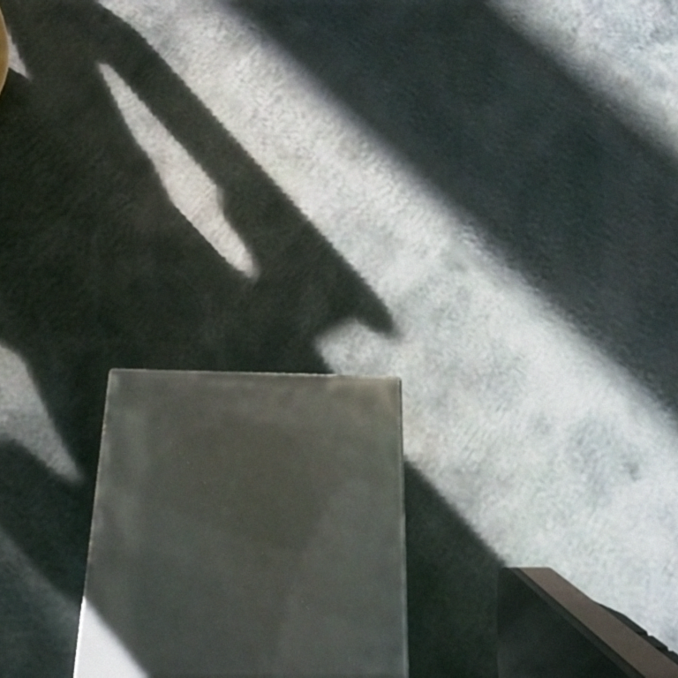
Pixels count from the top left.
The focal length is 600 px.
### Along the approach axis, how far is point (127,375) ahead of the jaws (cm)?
3 centimeters

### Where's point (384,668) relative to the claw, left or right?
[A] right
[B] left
[A] right

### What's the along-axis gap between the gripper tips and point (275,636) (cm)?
2 centimeters

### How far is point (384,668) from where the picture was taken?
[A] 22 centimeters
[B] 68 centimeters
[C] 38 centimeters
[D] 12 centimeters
[D] 12 centimeters

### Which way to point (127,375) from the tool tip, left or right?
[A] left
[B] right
[A] left

